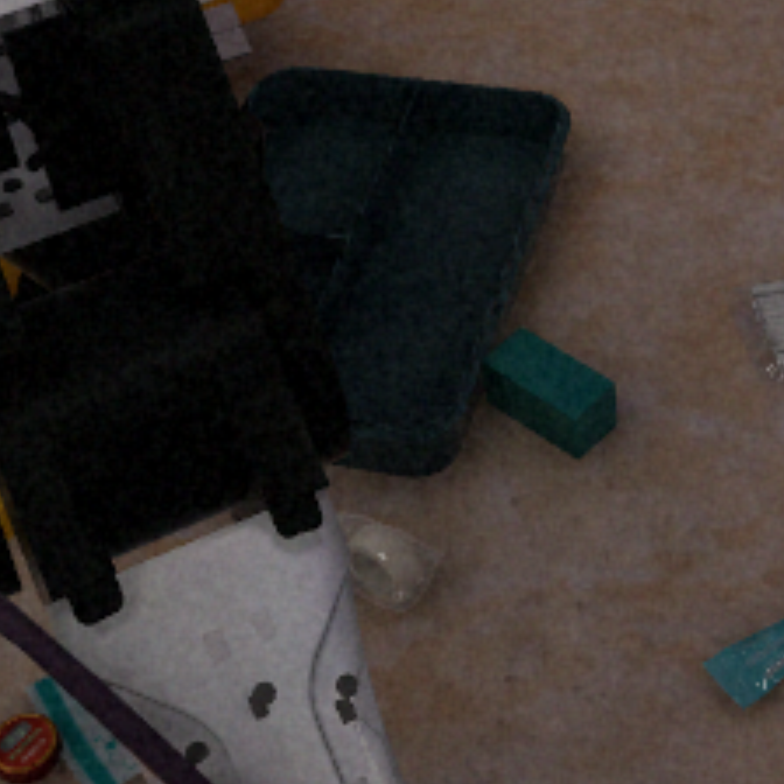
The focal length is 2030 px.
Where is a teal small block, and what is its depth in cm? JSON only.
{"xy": [575, 397], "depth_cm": 81.1}
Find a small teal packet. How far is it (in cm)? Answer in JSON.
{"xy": [747, 663], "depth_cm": 73.2}
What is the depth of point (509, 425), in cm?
83.9
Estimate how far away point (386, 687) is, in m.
0.75
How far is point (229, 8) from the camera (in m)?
0.81
